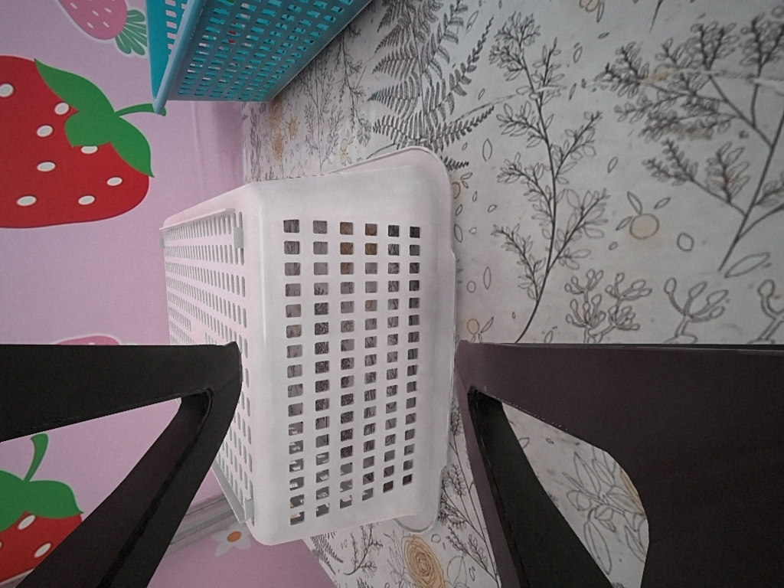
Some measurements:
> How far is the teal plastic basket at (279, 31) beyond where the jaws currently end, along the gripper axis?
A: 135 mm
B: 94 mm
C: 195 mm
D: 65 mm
C: 195 mm
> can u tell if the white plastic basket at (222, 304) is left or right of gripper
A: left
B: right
A: left
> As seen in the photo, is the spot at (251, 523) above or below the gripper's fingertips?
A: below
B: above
A: below
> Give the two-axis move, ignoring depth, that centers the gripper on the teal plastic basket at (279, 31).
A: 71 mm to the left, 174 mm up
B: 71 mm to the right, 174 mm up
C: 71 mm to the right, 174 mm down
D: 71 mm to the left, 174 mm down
A: 71 mm to the left, 174 mm up
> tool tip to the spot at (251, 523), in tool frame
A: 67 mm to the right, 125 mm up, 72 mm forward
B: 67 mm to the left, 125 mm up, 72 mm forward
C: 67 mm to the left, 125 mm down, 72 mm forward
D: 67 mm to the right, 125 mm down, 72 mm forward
C: 67 mm to the left, 125 mm down, 72 mm forward
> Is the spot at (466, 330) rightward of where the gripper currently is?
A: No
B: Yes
B: Yes
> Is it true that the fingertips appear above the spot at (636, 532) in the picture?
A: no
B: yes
B: yes
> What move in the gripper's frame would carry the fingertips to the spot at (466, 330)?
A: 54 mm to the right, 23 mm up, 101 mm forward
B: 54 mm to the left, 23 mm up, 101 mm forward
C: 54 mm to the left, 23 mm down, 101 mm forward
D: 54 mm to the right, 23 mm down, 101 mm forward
D: 54 mm to the right, 23 mm down, 101 mm forward
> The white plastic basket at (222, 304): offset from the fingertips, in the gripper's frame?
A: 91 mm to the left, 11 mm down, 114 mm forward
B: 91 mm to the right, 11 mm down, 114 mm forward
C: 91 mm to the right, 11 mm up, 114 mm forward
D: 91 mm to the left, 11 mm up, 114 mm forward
A: 91 mm to the left, 11 mm down, 114 mm forward
